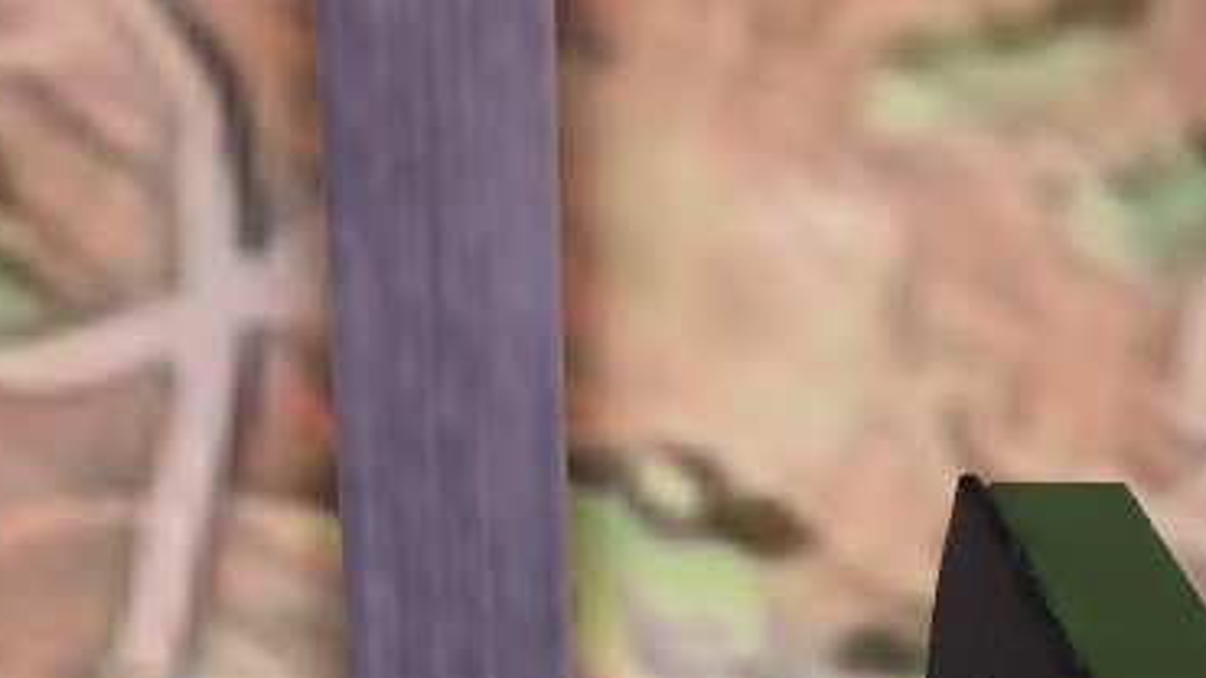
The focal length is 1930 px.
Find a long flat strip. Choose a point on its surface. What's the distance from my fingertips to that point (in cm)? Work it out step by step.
Where the fingertips would meet: pixel (322, 616), depth ≈ 10.5 cm
Long flat strip: pixel (428, 193), depth ≈ 20.8 cm
Forward = object depth - fingertip depth = 20.8 - 10.5 = 10.3 cm
Right of the fingertips ≈ 0.3 cm
Down from the fingertips ≈ -1.8 cm
Distance = √(forward² + right² + down²) = √(10.3² + 0.3² + (-1.8)²) = 10.5 cm
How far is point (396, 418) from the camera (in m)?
0.22
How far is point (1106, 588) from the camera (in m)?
0.09
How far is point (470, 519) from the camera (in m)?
0.22
